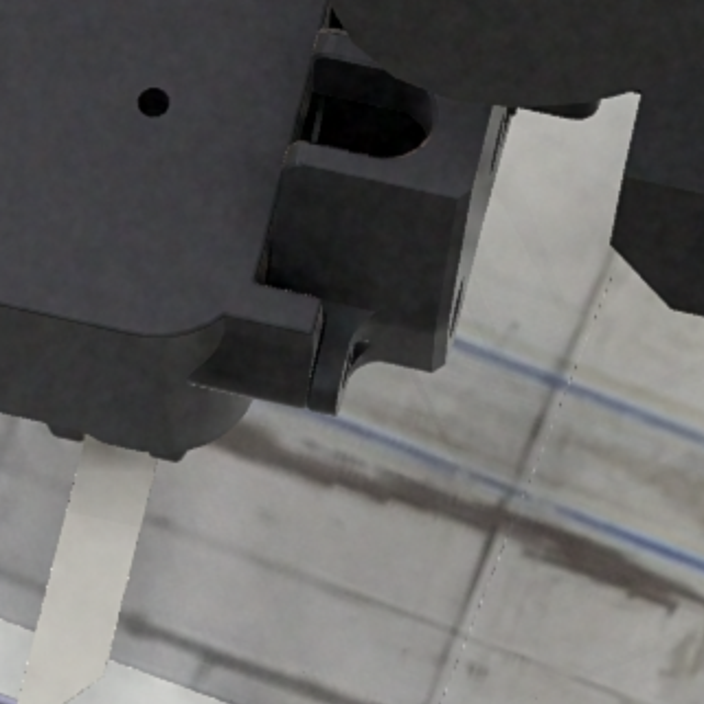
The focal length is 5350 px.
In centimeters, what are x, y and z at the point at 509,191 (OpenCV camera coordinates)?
(2.1, -2.1, 70.1)

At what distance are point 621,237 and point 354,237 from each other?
0.199 ft

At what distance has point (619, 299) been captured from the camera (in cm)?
69.7

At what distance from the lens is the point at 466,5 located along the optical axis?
45.7cm

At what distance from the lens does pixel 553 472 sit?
0.691 metres

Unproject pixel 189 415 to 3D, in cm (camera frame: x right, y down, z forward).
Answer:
(-1.6, 0.6, 52.9)

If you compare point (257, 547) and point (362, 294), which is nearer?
point (362, 294)

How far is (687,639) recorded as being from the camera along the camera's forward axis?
685mm

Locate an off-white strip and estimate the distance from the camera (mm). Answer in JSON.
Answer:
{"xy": [101, 542], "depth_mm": 648}

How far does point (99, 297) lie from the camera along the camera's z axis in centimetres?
51.0

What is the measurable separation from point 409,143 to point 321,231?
0.030m

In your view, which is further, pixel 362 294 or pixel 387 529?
pixel 387 529

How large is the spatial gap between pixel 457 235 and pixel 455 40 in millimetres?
51

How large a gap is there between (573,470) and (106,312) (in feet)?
0.622

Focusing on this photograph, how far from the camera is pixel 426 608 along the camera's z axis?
687mm

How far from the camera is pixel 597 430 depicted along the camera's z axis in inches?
27.26

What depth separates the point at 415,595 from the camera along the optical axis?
0.687 meters
